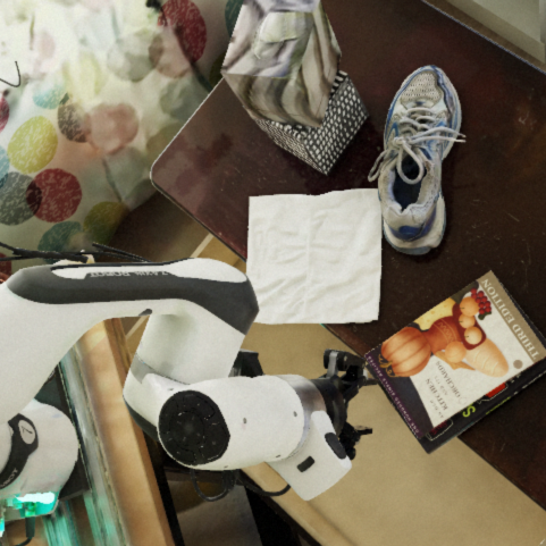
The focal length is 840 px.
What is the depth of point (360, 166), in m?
1.271
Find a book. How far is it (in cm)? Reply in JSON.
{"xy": [465, 334], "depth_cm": 110.7}
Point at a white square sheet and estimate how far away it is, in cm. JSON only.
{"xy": [322, 276], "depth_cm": 124.5}
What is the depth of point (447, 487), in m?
1.412
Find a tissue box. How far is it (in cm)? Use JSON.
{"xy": [305, 57], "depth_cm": 105.3}
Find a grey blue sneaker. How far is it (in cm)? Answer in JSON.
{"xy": [418, 164], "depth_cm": 113.2}
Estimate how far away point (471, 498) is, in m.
1.396
